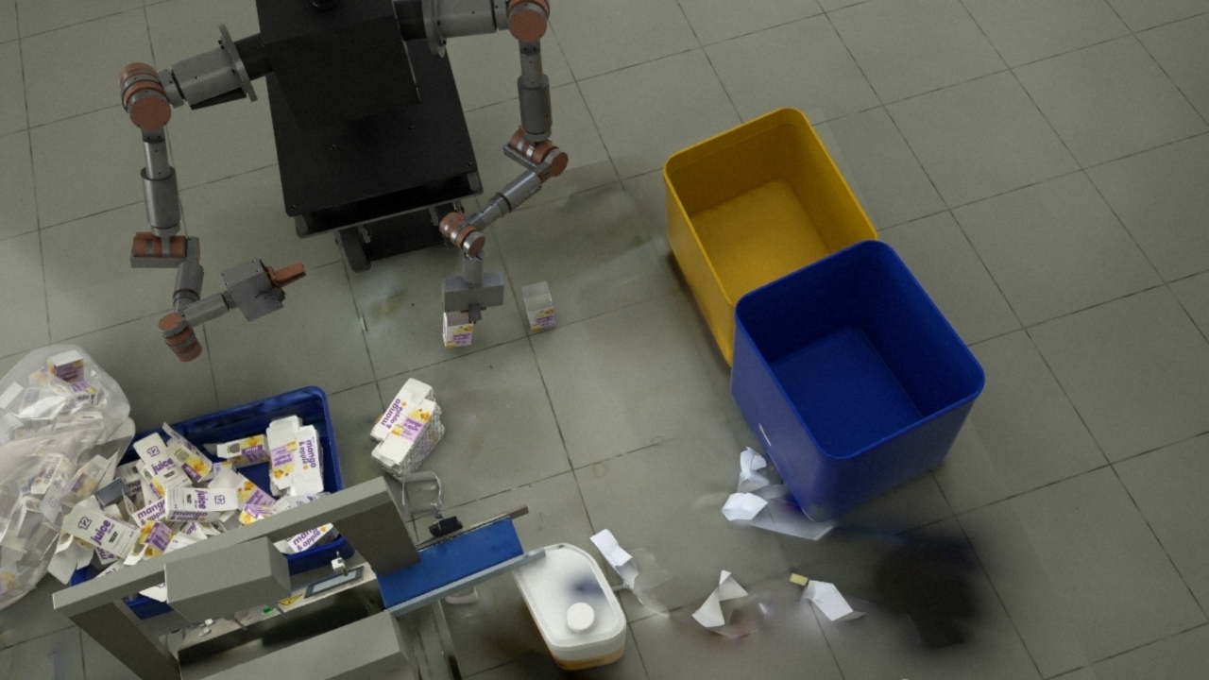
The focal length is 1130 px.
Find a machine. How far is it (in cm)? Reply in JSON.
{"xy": [221, 579], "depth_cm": 192.6}
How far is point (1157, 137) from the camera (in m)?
3.136
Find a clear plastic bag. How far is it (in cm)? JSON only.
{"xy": [45, 412], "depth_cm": 254.0}
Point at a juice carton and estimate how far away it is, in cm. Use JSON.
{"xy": [185, 458], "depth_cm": 270.9}
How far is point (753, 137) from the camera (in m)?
2.908
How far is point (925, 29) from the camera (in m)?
3.388
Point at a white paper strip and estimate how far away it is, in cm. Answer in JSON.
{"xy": [729, 590], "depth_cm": 254.1}
